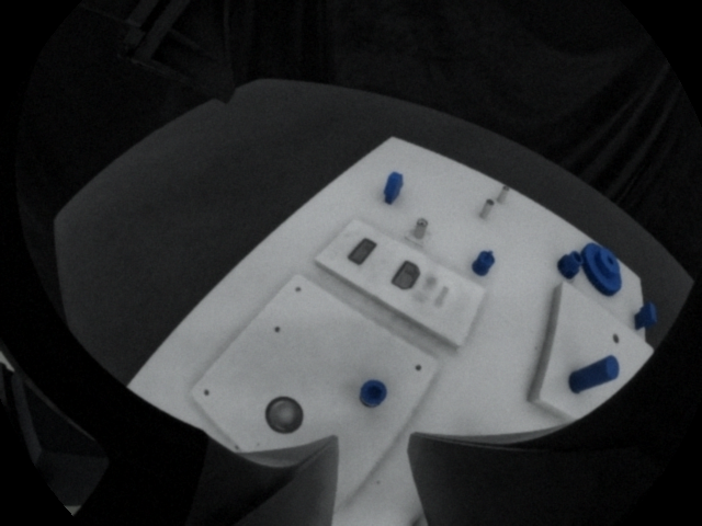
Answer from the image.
**If I'm the end effector, what's the offset to the blue block near column 394, row 192 from my fingertips (cm)?**
2.8 centimeters right, 10.8 centimeters up and 15.0 centimeters forward to reach the blue block near column 394, row 192.

**How far in the gripper's pointing direction does the blue stepped cylinder near column 483, row 258 lie beyond the fingertips (cm)?**
About 10.5 centimeters along the axis.

**Operator question: how far should I jog the arm left/right and up/down to center on the large blue gear near column 607, row 267 (cm)?**
Move 24.2 centimeters right and 5.1 centimeters up to align with the large blue gear near column 607, row 267.

**You're trying to reach the blue rectangular block near column 640, row 316. Move left or right?**
Right for the blue rectangular block near column 640, row 316.

**From the wrist camera, does the surface at column 264, row 296 show up left or right of the gripper?**
Left, as far as I can tell.

